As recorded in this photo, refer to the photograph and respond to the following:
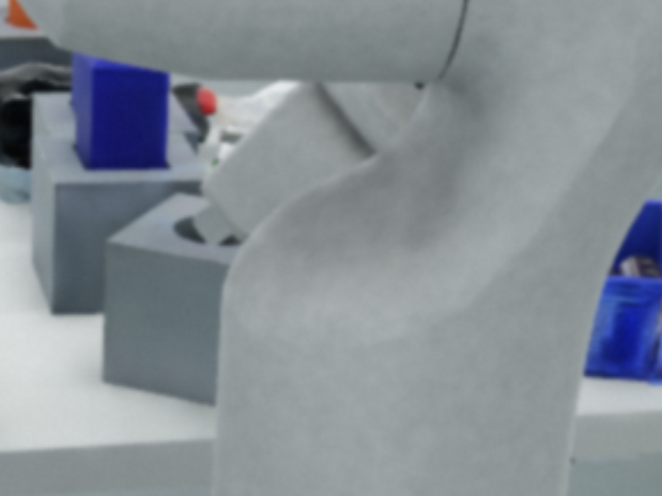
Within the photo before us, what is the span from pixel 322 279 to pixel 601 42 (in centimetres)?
10.4

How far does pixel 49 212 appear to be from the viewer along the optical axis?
1238mm

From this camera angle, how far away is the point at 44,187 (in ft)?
4.112

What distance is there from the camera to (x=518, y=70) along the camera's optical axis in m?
0.610

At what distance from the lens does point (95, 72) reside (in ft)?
4.003

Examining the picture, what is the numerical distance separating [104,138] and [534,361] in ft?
2.069

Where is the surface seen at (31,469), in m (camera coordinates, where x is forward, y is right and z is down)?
(1.080, -0.147, 0.109)

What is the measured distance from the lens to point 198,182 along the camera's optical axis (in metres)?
1.235

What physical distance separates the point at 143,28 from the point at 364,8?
0.060 meters

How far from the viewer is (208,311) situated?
112.2cm

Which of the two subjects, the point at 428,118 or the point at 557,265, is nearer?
the point at 557,265

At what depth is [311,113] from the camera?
38.65 inches

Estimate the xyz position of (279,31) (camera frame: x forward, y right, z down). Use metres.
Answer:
(0.596, -0.014, -0.059)

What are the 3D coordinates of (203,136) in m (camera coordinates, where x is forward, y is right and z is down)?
(1.479, -0.086, -0.075)

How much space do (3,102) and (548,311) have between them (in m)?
0.828

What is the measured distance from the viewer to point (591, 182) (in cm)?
61.8

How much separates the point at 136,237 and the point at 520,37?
557 mm

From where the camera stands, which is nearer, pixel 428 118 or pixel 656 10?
pixel 656 10

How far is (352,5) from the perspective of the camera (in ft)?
1.941

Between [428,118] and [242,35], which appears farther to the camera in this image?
[428,118]

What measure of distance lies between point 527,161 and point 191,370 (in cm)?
54.2
